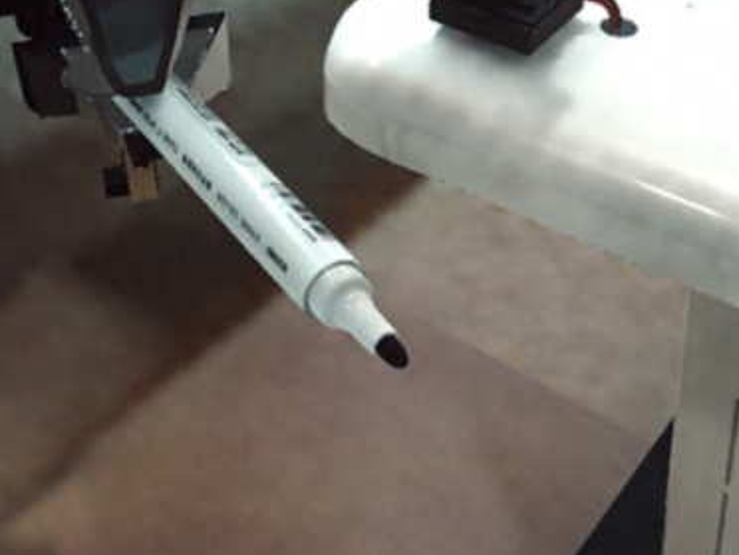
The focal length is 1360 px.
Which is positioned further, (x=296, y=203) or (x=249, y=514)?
(x=249, y=514)

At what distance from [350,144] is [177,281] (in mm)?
350

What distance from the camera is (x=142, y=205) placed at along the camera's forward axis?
5.609 ft

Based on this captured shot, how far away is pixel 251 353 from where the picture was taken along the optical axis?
151.7 centimetres

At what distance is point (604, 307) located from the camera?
1592 millimetres

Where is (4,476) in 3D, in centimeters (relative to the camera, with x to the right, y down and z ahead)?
(-36.4, 19.8, 137.5)

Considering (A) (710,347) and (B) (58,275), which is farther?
(B) (58,275)

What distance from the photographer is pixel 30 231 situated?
65.55 inches

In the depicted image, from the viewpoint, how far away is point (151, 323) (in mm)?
1549

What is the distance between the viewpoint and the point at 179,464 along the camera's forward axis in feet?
4.57

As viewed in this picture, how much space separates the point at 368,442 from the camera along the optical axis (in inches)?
55.99

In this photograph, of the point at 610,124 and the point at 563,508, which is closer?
the point at 610,124

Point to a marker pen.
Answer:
(277, 229)

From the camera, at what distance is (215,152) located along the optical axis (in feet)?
1.01

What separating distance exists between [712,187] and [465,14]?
148 millimetres

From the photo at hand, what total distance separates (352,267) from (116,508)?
1.12m

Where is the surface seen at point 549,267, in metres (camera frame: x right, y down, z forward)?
(0.218, -0.012, 1.644)

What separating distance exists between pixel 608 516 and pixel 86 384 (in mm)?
595
